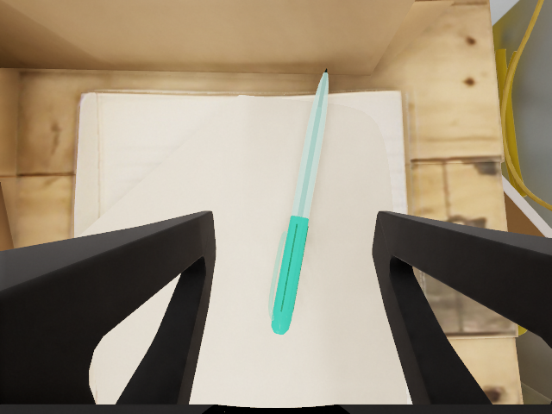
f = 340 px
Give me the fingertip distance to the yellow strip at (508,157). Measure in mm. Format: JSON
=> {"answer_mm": 409}
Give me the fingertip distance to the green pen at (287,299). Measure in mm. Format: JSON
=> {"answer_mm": 90}
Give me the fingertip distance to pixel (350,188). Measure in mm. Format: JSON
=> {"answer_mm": 105}
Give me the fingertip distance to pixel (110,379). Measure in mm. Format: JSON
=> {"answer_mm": 158}
